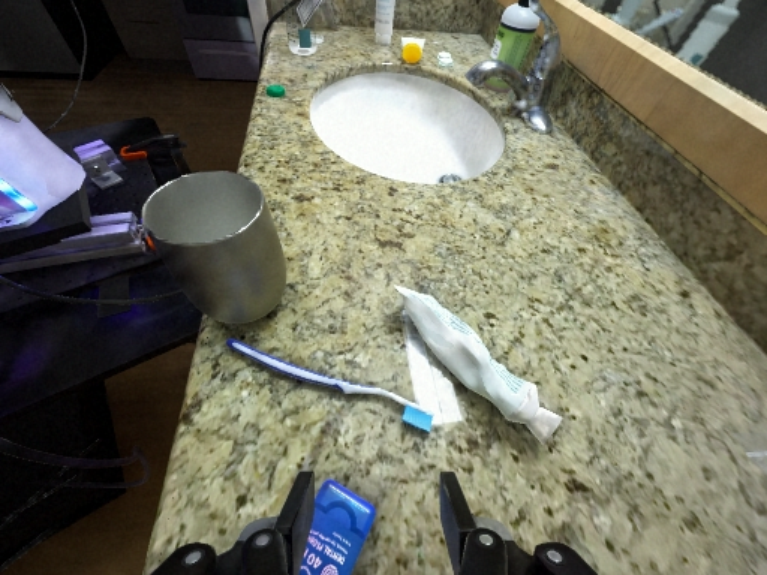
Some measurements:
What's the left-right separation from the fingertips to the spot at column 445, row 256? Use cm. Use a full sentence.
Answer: The side offset from the fingertips to the spot at column 445, row 256 works out to 7.4 cm to the right.
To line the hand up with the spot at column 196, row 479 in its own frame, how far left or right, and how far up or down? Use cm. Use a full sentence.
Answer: The alignment correction needed for the spot at column 196, row 479 in the tool frame is 12.6 cm to the left and 3.9 cm down.
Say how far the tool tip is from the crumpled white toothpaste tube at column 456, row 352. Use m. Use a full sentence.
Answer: Measured from the fingertips, the crumpled white toothpaste tube at column 456, row 352 is 0.138 m away.
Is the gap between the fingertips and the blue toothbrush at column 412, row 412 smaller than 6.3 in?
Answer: yes
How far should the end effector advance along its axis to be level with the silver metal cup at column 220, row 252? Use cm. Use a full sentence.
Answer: In the gripper's forward direction, the gap from the tips to the silver metal cup at column 220, row 252 measures 5.7 cm.
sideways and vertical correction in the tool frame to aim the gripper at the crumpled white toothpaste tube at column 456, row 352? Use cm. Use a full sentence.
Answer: Aligning the claw with the crumpled white toothpaste tube at column 456, row 352 in the gripper frame takes 6.4 cm to the right and 4.0 cm up.
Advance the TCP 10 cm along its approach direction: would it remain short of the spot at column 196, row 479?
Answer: no
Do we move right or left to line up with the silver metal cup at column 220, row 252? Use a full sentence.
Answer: The lateral correction needed for the silver metal cup at column 220, row 252 is to the left.
